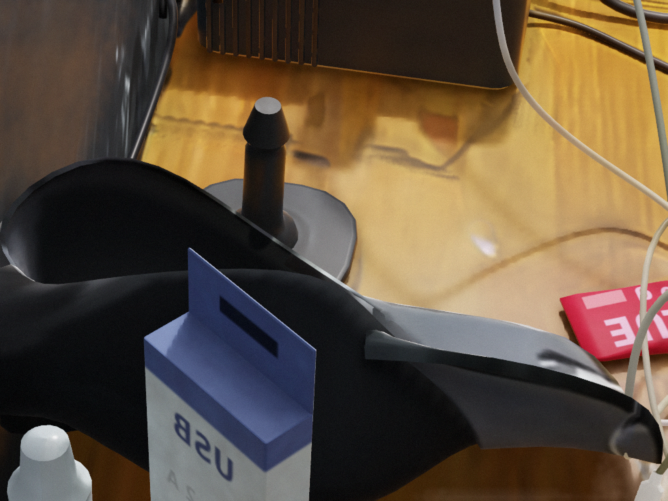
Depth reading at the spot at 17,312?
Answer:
~62.7 cm
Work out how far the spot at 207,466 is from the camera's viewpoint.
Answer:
~57.6 cm
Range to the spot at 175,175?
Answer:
~76.8 cm
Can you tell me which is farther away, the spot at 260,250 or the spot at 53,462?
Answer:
the spot at 260,250
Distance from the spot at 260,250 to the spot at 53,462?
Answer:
~23.9 cm
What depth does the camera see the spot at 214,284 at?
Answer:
~55.8 cm
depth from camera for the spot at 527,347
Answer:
~77.0 cm
